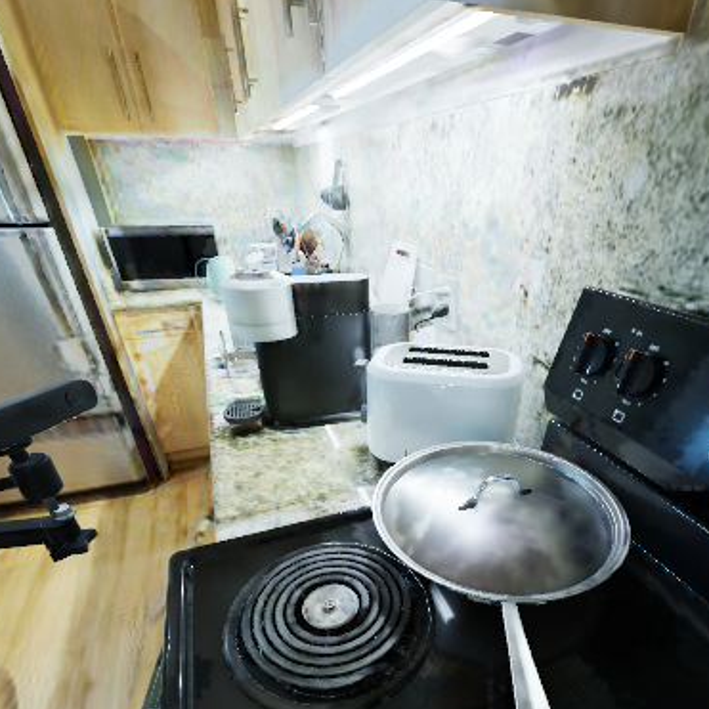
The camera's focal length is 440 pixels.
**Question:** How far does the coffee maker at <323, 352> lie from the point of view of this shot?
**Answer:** approx. 94.9 centimetres

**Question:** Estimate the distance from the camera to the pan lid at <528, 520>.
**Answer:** approx. 45.9 centimetres

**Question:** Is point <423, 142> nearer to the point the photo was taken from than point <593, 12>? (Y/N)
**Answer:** N

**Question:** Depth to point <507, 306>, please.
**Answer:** approx. 88.8 centimetres

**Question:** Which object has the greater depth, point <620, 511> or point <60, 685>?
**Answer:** point <60, 685>

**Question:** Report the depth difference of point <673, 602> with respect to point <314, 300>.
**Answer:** approx. -52.9 centimetres

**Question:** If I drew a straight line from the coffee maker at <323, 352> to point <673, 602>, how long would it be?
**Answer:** approx. 74.0 centimetres

